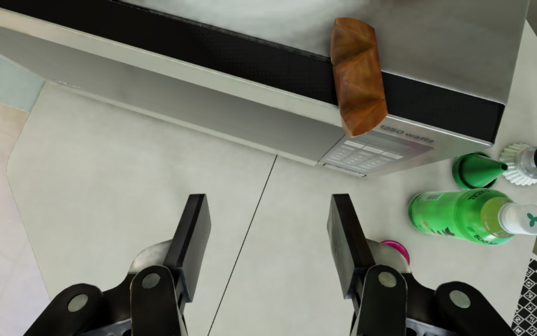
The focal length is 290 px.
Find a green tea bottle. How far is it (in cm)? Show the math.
Location: (448, 213)
Edge pixels: (463, 190), (463, 239)
Span in the image = 239 − 190 = 49 px
Actual span ≈ 6.1 cm
Depth = focal length × actual span / span in the image = 290 × 6.1 / 49 = 36.1 cm
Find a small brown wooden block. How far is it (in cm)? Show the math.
Location: (350, 37)
Edge pixels: (348, 17), (366, 132)
Span in the image = √((366 − 348)² + (132 − 17)²) = 116 px
Actual span ≈ 7.2 cm
Depth = focal length × actual span / span in the image = 290 × 7.2 / 116 = 18.0 cm
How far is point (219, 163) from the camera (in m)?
0.504
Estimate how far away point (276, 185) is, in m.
0.497
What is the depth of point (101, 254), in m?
0.491
